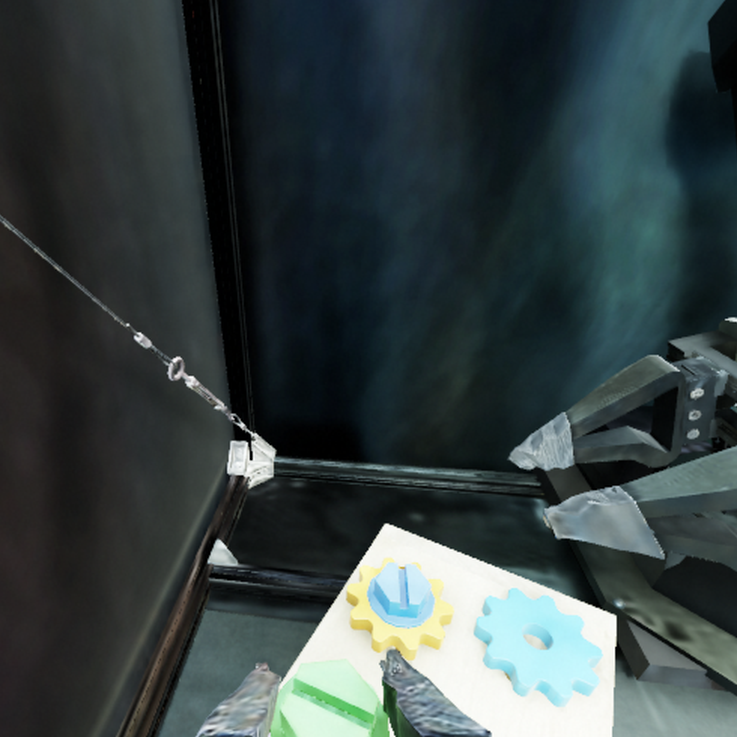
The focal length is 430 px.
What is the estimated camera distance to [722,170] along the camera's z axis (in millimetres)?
485

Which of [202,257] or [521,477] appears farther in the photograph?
[521,477]

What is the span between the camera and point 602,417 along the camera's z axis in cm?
23.0

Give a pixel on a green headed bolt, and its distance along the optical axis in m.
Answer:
(328, 710), 0.104 m

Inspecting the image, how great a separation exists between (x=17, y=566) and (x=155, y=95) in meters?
0.30

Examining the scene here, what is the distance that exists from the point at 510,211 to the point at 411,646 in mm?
356

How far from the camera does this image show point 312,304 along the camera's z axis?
1.418 ft

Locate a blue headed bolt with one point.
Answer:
(394, 606)

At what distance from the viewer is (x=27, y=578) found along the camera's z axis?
15.9 cm

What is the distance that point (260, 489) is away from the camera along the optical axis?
472mm

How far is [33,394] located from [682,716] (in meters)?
0.45

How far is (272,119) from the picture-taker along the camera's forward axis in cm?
37.4

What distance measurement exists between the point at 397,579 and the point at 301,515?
0.851 feet

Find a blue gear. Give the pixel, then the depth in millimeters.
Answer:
[540,621], 205 millimeters

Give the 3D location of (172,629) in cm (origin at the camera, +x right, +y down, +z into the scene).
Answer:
(-15.3, 20.4, 28.4)

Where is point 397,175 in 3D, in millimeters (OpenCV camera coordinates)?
(17, -148, 385)

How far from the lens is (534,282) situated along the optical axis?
1.479 ft

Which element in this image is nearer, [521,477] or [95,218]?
[95,218]

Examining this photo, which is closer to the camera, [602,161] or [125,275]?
[125,275]

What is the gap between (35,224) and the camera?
17.9cm
